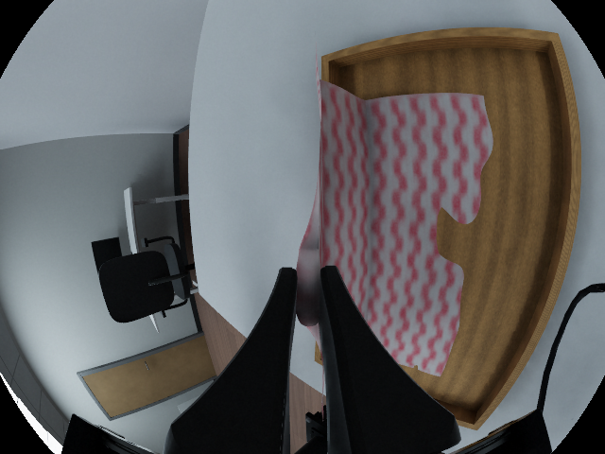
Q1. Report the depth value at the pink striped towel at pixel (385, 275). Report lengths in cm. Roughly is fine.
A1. The pink striped towel at pixel (385, 275) sits about 18 cm away.

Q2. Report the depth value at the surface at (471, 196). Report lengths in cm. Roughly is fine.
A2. The surface at (471, 196) sits about 13 cm away.

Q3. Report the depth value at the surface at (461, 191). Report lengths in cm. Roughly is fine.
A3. The surface at (461, 191) sits about 13 cm away.

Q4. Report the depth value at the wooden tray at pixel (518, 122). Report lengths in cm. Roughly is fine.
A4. The wooden tray at pixel (518, 122) sits about 9 cm away.

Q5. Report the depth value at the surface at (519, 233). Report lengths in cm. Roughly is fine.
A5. The surface at (519, 233) sits about 11 cm away.

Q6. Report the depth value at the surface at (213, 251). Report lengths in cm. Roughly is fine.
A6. The surface at (213, 251) sits about 43 cm away.

